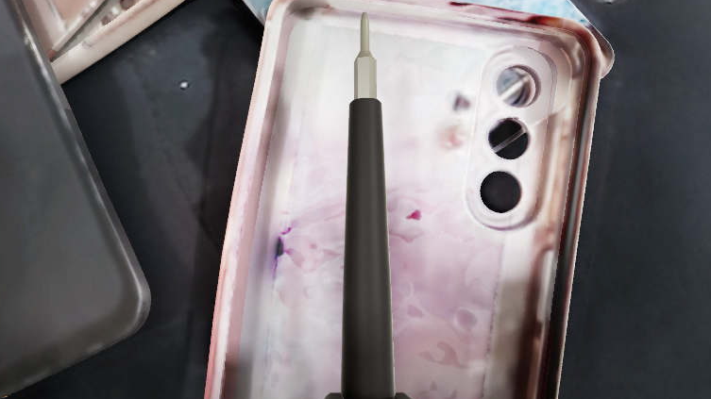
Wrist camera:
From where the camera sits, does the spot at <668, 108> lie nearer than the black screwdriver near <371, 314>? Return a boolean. false
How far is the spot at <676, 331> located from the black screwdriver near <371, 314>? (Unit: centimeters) approximately 9.6 centimeters
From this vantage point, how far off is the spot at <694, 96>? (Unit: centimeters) approximately 12.5 centimeters
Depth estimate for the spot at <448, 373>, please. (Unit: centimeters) approximately 10.5 centimeters
